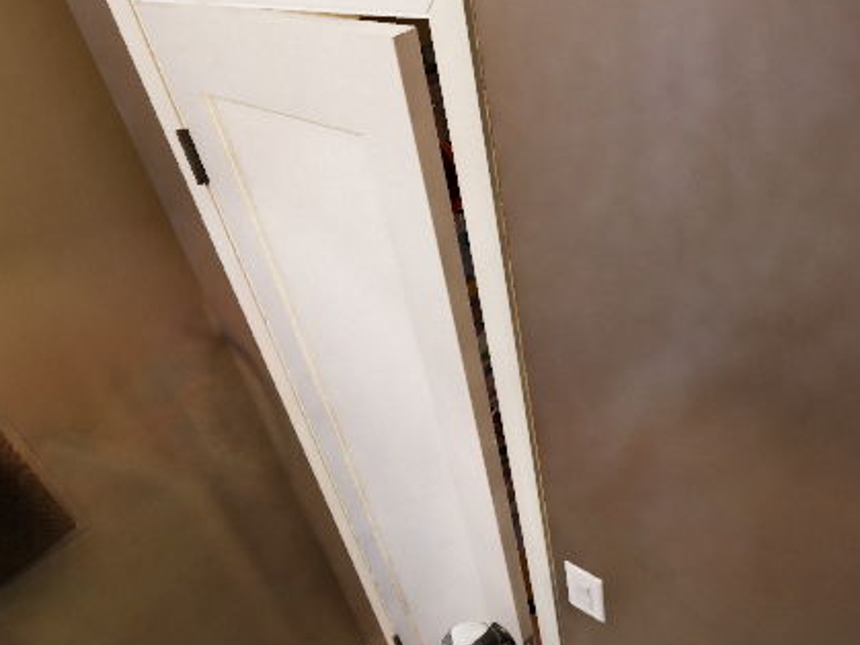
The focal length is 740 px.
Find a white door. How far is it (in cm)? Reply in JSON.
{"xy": [308, 181], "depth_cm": 104.7}
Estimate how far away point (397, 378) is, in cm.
121.4
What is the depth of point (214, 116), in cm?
112.0
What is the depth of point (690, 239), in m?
0.70
